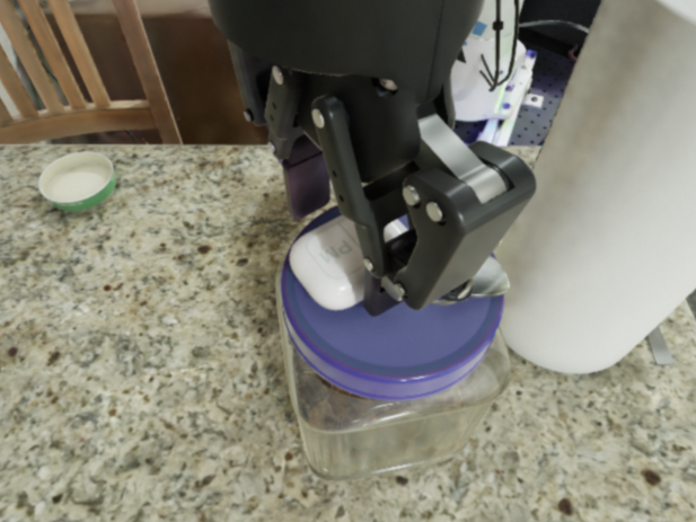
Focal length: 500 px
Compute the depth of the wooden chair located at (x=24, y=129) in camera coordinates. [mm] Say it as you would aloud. nine hundred sixty millimetres
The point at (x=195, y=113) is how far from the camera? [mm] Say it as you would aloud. one thousand four hundred ninety-seven millimetres
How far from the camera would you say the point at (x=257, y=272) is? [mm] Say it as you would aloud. four hundred sixty-three millimetres
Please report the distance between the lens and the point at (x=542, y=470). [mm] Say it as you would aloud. three hundred sixty-three millimetres
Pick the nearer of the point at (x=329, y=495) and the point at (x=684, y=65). the point at (x=684, y=65)
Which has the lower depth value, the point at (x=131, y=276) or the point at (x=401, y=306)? the point at (x=401, y=306)
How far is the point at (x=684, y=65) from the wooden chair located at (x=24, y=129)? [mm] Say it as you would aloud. one thousand ninety-one millimetres
